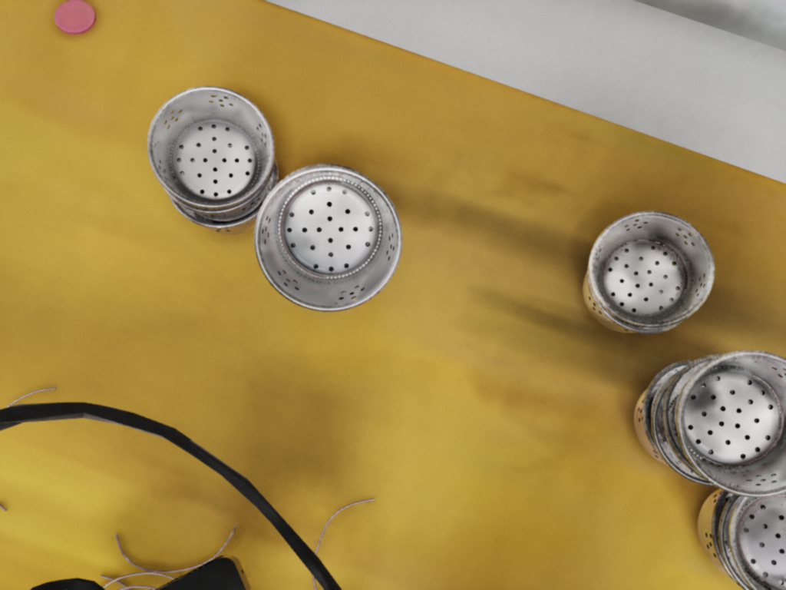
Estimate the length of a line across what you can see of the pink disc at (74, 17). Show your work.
Physical size ~ 3.1 cm
Edge pixels: (54, 17), (95, 17)
Size in the image = 95 - 54 = 41 px
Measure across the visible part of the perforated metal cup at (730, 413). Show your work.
Physical size ~ 7.2 cm
Edge pixels: (730, 351), (730, 493)
Size in the image = 493 - 351 = 142 px
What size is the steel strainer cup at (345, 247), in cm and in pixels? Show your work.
Physical size ~ 7.4 cm
Edge pixels: (261, 205), (394, 271)
Size in the image = sqrt((394 - 261)**2 + (271 - 205)**2) = 148 px
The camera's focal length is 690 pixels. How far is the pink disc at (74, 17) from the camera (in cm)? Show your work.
Depth = focal length * physical size / size in the image = 690 * 3.1 / 41 = 52.2 cm
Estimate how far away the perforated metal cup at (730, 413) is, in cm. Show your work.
Depth = focal length * physical size / size in the image = 690 * 7.2 / 142 = 35.0 cm
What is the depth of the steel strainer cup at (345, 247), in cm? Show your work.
Depth = focal length * physical size / size in the image = 690 * 7.4 / 148 = 34.5 cm
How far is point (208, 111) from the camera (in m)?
0.45
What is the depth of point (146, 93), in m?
0.52
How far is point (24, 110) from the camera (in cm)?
51.2
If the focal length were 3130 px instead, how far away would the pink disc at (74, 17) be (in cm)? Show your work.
Depth = focal length * physical size / size in the image = 3130 * 3.1 / 41 = 236.7 cm
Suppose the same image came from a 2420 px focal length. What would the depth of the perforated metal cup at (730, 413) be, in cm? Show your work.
Depth = focal length * physical size / size in the image = 2420 * 7.2 / 142 = 122.7 cm
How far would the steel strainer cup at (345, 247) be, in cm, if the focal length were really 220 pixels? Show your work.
Depth = focal length * physical size / size in the image = 220 * 7.4 / 148 = 11.0 cm
